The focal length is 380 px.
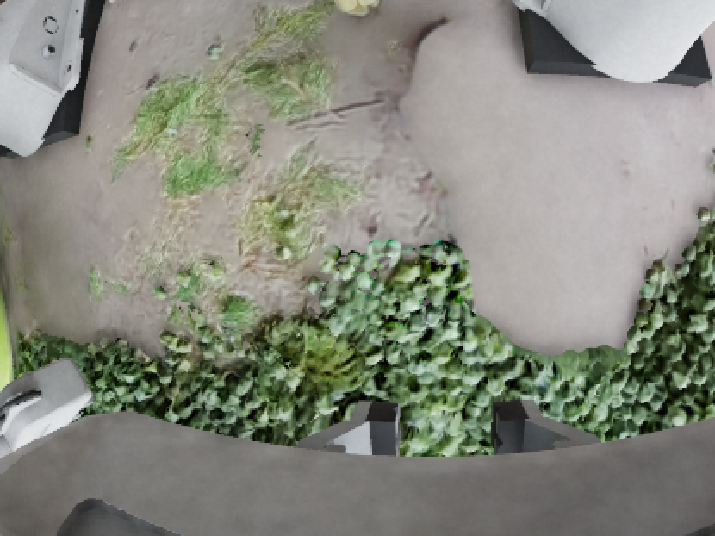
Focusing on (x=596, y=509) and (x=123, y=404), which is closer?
(x=596, y=509)

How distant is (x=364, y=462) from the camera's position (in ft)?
0.257

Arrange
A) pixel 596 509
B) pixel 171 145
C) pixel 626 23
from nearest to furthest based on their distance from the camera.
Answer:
pixel 596 509 → pixel 626 23 → pixel 171 145

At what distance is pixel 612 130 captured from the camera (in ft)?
0.780

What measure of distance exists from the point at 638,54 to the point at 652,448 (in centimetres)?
25.6

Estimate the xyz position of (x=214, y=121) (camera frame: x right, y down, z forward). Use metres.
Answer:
(-0.127, -0.120, 0.298)

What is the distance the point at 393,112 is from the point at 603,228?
0.611 ft

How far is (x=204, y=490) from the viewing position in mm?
66

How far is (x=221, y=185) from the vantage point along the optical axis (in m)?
0.298

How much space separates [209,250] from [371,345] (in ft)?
0.508

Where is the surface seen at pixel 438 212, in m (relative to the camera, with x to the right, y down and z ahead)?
(0.059, -0.040, 0.271)

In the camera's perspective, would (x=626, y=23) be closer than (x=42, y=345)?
Yes

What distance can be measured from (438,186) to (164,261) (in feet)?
0.801

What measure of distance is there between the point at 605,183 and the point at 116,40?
506mm

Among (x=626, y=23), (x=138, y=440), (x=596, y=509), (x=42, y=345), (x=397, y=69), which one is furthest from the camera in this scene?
(x=42, y=345)

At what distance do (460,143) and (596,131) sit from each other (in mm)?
112

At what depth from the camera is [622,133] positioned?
23.6 centimetres

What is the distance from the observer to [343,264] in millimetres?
287

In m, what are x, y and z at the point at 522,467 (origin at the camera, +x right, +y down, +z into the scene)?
(0.033, 0.044, 0.069)

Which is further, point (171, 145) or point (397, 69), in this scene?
point (171, 145)

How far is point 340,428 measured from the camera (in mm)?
110

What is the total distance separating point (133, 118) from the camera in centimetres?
31.6

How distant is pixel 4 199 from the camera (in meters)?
0.375
